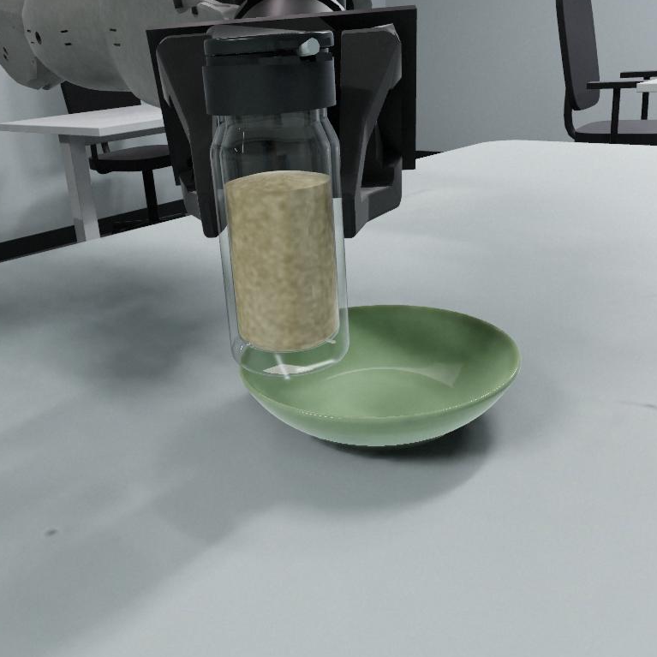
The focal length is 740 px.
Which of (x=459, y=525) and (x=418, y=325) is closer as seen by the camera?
(x=459, y=525)

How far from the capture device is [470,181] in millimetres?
676

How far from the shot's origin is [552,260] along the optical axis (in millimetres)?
434

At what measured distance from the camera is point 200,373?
316 millimetres

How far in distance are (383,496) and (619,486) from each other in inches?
2.74

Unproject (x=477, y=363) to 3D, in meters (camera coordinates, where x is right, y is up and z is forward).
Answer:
(0.056, -0.013, 0.280)

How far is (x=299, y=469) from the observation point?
24.1 centimetres

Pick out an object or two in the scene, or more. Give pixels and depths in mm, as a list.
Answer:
- light green dish (421, 366): 295 mm
- seasoning shaker bottle (265, 277): 211 mm

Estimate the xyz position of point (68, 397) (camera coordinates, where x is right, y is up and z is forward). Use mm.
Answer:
(-107, -28, 302)

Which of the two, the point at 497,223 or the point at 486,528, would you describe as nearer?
the point at 486,528

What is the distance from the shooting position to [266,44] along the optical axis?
0.612ft

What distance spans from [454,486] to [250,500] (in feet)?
0.204

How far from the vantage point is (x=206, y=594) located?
0.190 metres

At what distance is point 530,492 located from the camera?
0.732 feet

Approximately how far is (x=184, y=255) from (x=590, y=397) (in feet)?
0.999

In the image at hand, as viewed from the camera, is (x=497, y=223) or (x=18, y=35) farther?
(x=18, y=35)

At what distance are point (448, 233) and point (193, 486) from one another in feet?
1.053

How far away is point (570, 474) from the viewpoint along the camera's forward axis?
0.756 ft
